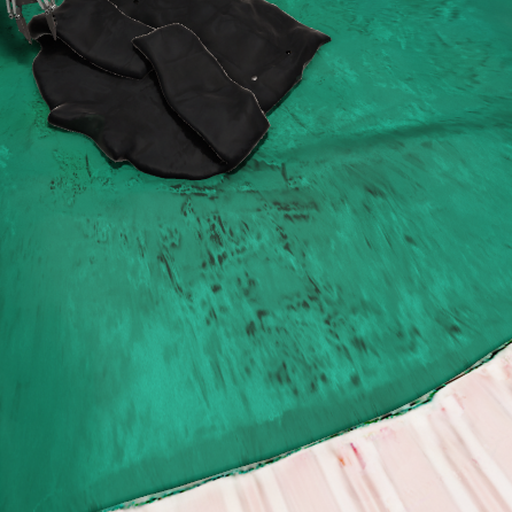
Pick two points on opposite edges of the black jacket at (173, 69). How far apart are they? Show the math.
Physical span ≈ 57.4 cm
Edges: (63, 2), (268, 128)
Span in the image = √((268 - 63)² + (128 - 2)²) = 241 px
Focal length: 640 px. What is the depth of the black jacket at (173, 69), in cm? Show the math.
Depth = focal length × physical span / span in the image = 640 × 57.4 / 241 = 152.4 cm
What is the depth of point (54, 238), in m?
1.29
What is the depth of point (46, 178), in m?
1.35
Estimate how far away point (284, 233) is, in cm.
132.0
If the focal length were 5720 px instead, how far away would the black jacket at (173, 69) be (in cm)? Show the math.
Depth = focal length × physical span / span in the image = 5720 × 57.4 / 241 = 1362.4 cm
